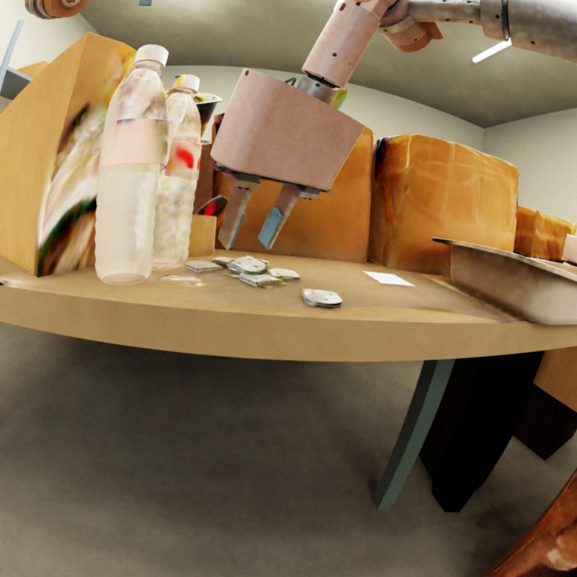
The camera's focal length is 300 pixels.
**Question:** need distance the hinge near [252, 266] to the rectangular tray near [554, 288]
Tell me briefly.
**Answer:** Estimated: 336 millimeters.

**Question:** Is the black slab near [498, 417] nearer to the camera than the hinge near [252, 266], or the other way round? Tell me briefly.
**Answer:** It's the hinge.

**Question:** how far away is the rectangular tray near [554, 288] from the camera in this shot
Tell me briefly.
**Answer:** The camera is 225 millimeters from the rectangular tray near [554, 288].

**Question:** how far is the black slab near [498, 417] from point [309, 244] in real life
Tell me briefly.
**Answer:** Roughly 621 millimeters in a straight line.

**Question:** How much farther into the scene does point [323, 171] lie than point [527, 46]? Tell me briefly.
**Answer:** Roughly 161 millimeters farther from the camera.

**Question:** Give the depth of the clear plastic bottle near [121, 213] relative to the camera. Tell me briefly.
**Answer:** Maybe 220 millimeters.

**Question:** With point [117, 79] as zero, what's the depth of point [74, 269]? Tell me briefly.
**Answer:** By about 55 millimeters.

**Question:** From where this photo was taken, how far away is point [309, 244]? Tell me briefly.
**Answer:** 504 millimeters.

